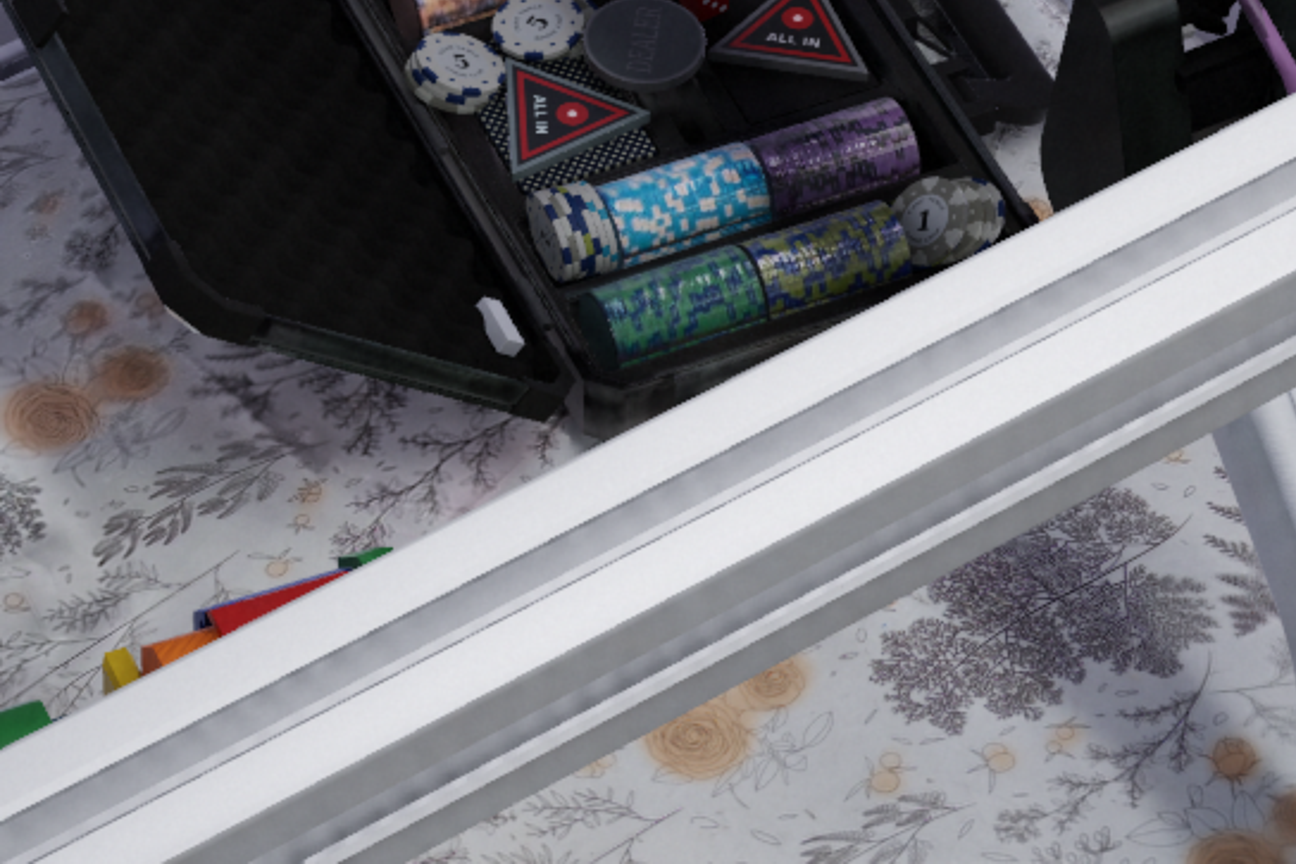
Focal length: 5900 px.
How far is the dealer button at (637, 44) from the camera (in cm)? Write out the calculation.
True size ≈ 5.3 cm
Opposite edges: (581, 44), (704, 44)
Size in the image = 704 - 581 = 123 px
Distance from the camera = focal length * true size / size in the image = 5900 * 5.3 / 123 = 254.2 cm
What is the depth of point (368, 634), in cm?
110.3
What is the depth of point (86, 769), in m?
1.08
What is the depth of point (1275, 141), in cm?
119.8
